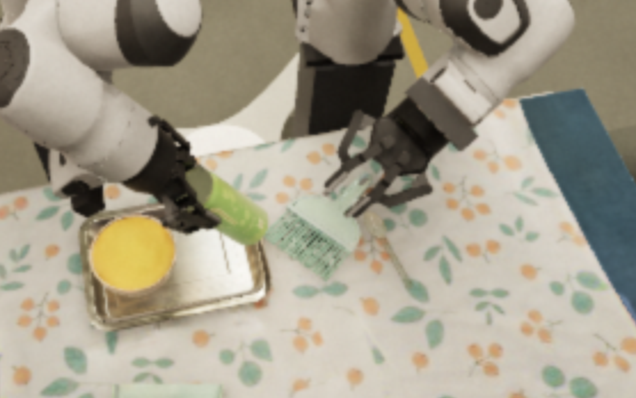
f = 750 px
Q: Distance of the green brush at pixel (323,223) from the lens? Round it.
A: about 1.10 metres
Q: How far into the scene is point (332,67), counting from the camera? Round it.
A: about 1.27 metres
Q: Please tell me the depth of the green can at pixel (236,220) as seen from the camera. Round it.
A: about 0.93 metres
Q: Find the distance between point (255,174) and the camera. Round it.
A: about 1.15 metres
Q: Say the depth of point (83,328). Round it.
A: about 0.99 metres
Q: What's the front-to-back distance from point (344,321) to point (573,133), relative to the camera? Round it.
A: about 0.20 metres
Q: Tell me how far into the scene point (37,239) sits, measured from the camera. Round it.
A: about 1.06 metres
